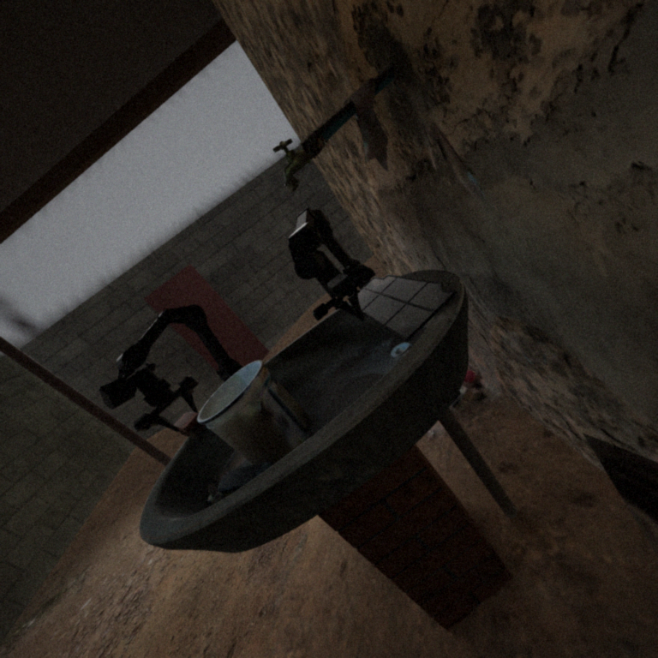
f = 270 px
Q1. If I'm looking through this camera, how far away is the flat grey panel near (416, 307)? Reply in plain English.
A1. Along the camera's viewing axis, the flat grey panel near (416, 307) is 51.7cm out.

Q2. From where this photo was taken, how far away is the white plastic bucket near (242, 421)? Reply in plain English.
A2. The depth of the white plastic bucket near (242, 421) is 51.9cm.

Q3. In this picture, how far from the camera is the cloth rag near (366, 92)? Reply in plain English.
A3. The range from the camera to the cloth rag near (366, 92) is 45.4cm.

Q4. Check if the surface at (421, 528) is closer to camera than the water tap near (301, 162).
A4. no

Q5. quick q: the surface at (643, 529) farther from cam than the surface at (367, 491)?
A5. no

